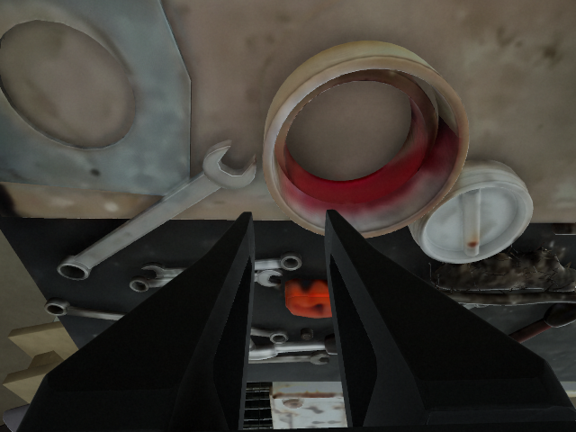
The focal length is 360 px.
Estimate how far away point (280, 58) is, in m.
0.166
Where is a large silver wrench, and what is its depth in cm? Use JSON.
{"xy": [137, 229], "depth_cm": 22.7}
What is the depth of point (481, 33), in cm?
16.1
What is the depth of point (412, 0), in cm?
15.2
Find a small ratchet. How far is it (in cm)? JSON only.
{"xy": [256, 354], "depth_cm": 32.9}
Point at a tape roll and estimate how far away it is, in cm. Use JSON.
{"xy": [436, 176], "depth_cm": 16.2}
